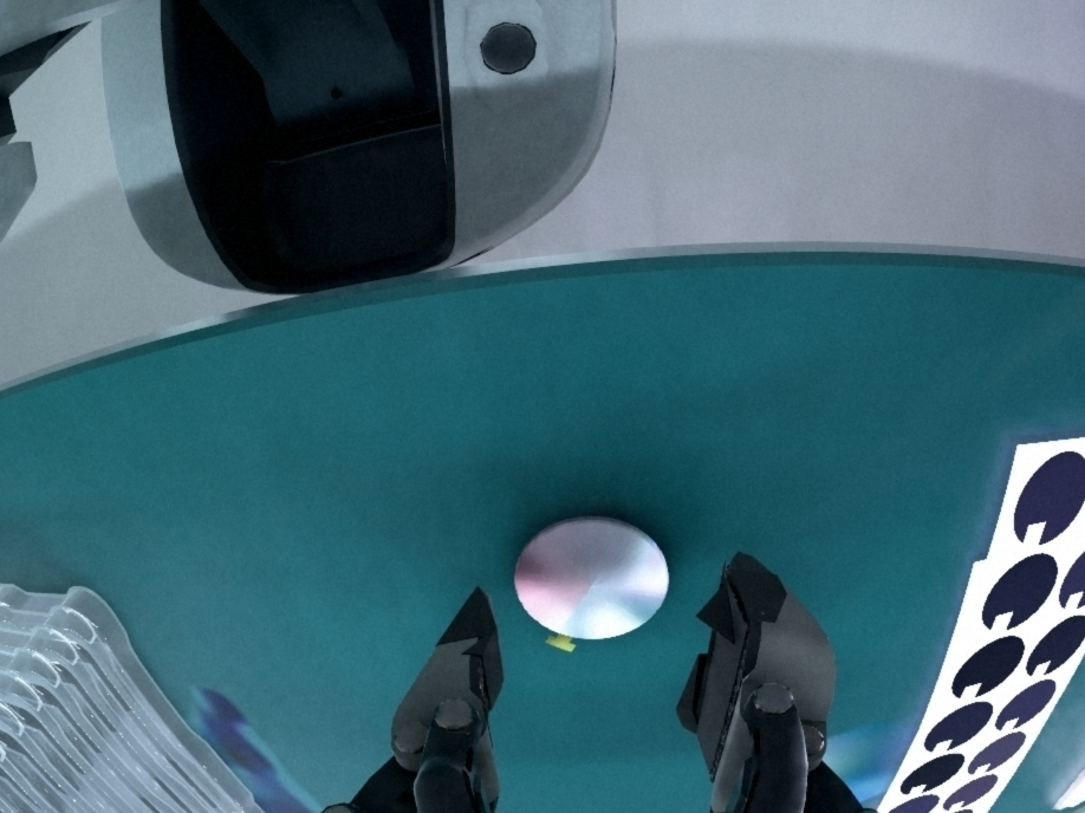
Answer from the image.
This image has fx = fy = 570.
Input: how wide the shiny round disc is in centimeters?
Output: 4.6 centimetres
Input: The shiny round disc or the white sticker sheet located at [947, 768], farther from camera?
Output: The white sticker sheet
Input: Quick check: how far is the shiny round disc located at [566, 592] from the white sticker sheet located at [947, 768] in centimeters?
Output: 23.5 centimetres
